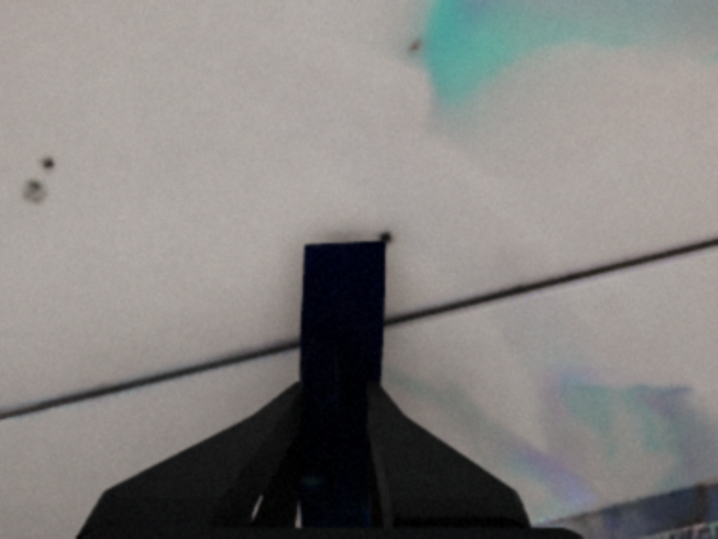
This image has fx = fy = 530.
Looking through the camera, pixel <133, 380> is about eighteen centimetres away.
Looking through the camera, pixel <679, 225> is about seventeen centimetres away.
Looking through the camera, pixel <201, 14> is about sixteen centimetres away.
Looking through the camera, pixel <42, 120> is about seventeen centimetres away.
Looking through the camera, pixel <672, 154> is about seventeen centimetres away.
Looking through the camera, pixel <457, 242> is about seventeen centimetres away.
Looking through the camera, pixel <404, 201> is about seventeen centimetres away.
Between pixel <457, 242> and pixel <42, 120>, the distance is fourteen centimetres.
